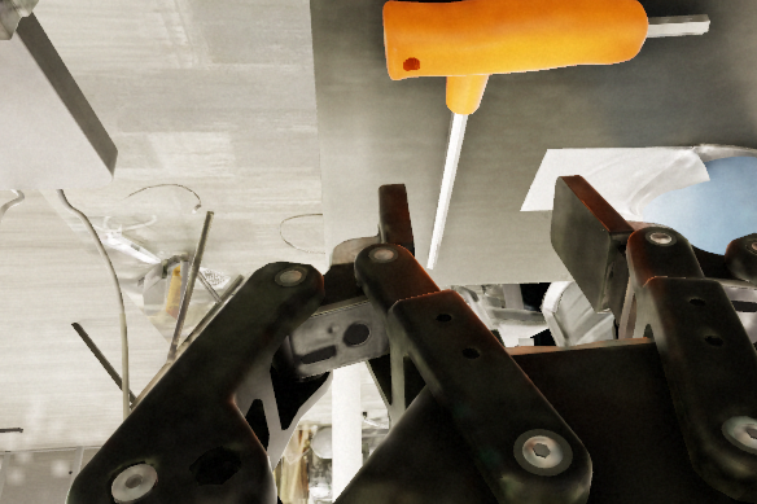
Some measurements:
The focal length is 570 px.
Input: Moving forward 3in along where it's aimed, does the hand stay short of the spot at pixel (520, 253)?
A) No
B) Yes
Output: B
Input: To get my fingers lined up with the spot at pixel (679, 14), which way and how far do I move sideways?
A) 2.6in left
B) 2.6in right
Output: B
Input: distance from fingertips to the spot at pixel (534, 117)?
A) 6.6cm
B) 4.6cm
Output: A
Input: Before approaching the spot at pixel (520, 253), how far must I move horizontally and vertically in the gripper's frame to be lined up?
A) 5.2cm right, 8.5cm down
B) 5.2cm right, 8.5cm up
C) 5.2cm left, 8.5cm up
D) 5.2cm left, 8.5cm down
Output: A
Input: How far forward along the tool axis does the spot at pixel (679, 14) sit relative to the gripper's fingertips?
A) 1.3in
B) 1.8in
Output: A
